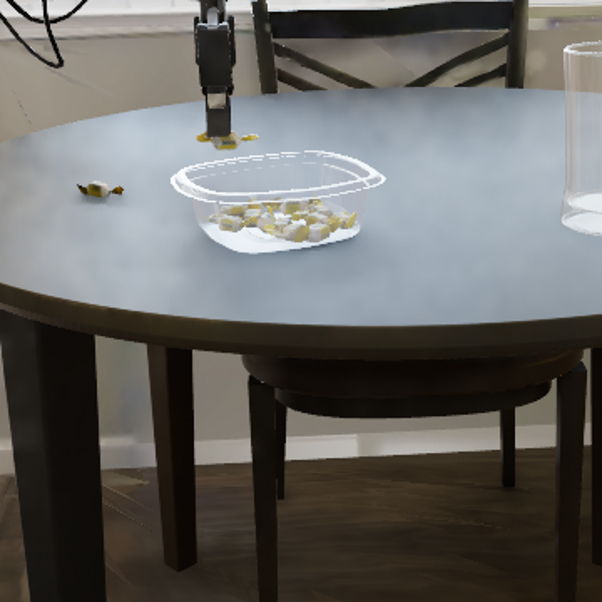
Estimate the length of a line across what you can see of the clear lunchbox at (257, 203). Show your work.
Physical span: about 15.1 cm
Opposite edges: (195, 212), (365, 190)
Apparent span = sqrt((365 - 195)^2 + (212 - 190)^2) = 171 px
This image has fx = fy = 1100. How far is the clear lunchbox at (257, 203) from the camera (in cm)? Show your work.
Depth = focal length * physical span / apparent span = 1100 * 15.1 / 171 = 97.1 cm
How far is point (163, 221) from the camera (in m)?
1.040
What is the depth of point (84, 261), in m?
0.926
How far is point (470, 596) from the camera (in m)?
1.685
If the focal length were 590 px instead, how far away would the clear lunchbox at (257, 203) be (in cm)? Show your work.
Depth = focal length * physical span / apparent span = 590 * 15.1 / 171 = 52.1 cm
